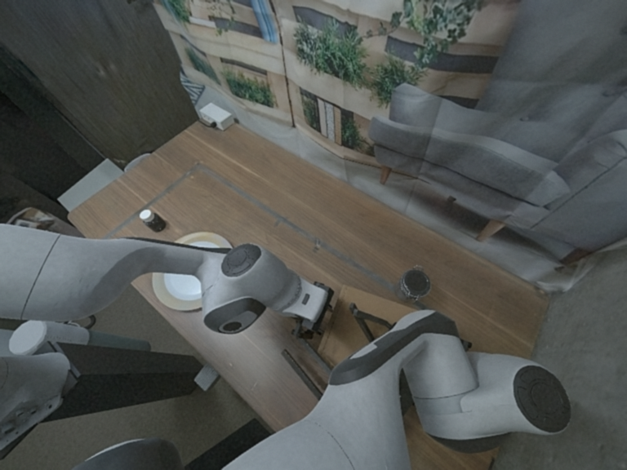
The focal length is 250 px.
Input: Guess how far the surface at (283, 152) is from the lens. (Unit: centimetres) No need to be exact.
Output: 105 centimetres
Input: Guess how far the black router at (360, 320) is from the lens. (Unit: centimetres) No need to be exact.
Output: 56 centimetres
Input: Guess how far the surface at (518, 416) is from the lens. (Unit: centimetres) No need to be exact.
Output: 30 centimetres
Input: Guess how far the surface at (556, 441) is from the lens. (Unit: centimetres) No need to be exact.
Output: 48 centimetres
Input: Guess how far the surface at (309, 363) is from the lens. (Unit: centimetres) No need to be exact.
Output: 68 centimetres
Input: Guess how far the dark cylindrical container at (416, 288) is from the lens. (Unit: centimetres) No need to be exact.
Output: 68 centimetres
